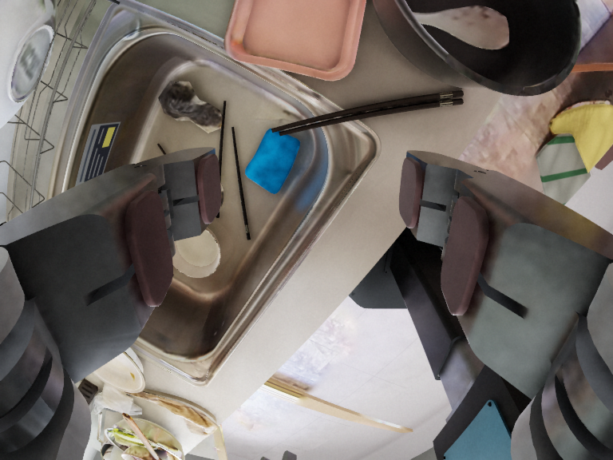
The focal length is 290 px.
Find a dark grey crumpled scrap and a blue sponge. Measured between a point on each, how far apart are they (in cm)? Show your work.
Dark grey crumpled scrap: at (179, 94), depth ≈ 46.0 cm
Blue sponge: at (271, 174), depth ≈ 53.4 cm
Offset across the image ≈ 22.1 cm
Depth offset = 53.4 - 46.0 = 7.4 cm
Straight-line distance = sqrt(offset across the image^2 + depth offset^2) = sqrt(22.1^2 + 7.4^2) = 23.3 cm
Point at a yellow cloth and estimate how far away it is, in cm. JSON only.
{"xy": [581, 120], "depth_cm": 82.1}
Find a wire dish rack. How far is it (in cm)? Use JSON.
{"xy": [81, 21], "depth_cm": 18.6}
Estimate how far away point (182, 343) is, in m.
0.536
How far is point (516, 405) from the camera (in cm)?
27.2
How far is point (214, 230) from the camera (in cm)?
61.0
